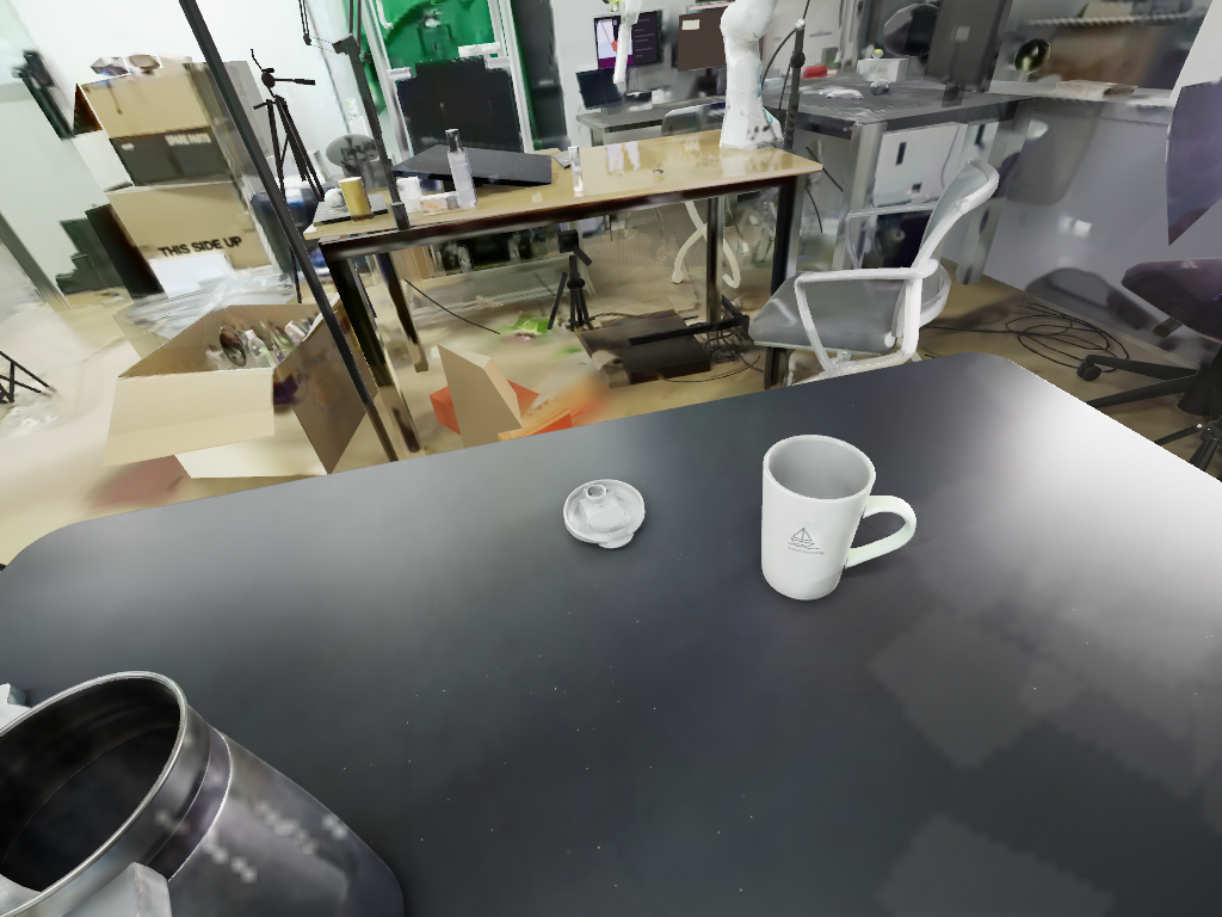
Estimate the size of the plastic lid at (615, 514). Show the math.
True span ≈ 8.6 cm
Endpoints: (563, 514), (644, 514)
Apparent span = 644 − 563 = 81 px
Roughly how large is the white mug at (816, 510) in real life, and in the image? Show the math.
True span ≈ 12.7 cm
Endpoints: (774, 445), (853, 565)
Apparent span = √((853 − 774)² + (565 − 445)²) = 144 px
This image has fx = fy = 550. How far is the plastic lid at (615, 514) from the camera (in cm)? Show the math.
Distance = focal length × true span ÷ apparent span = 550 × 8.6 ÷ 81 = 58.4 cm
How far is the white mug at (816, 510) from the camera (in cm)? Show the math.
Distance = focal length × true span ÷ apparent span = 550 × 12.7 ÷ 144 = 48.5 cm
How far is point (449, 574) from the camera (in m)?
0.56
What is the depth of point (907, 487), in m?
0.59
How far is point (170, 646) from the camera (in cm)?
51.8
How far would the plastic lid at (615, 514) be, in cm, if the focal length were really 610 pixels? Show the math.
Distance = focal length × true span ÷ apparent span = 610 × 8.6 ÷ 81 = 64.8 cm
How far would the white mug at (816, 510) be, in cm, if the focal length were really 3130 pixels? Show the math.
Distance = focal length × true span ÷ apparent span = 3130 × 12.7 ÷ 144 = 276.0 cm
